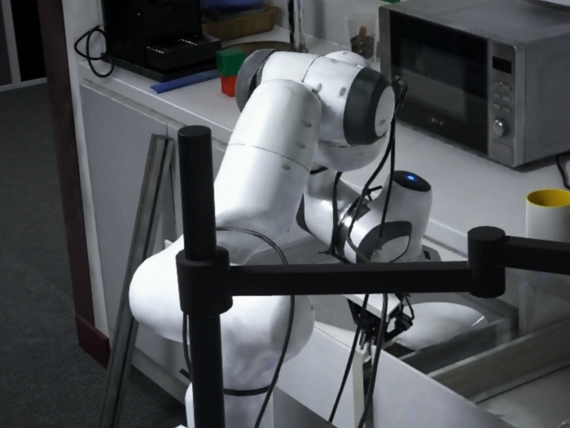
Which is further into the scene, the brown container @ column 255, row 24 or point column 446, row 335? the brown container @ column 255, row 24
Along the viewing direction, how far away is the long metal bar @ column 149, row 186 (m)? 3.27 metres
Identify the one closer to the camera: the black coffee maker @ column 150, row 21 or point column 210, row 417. point column 210, row 417
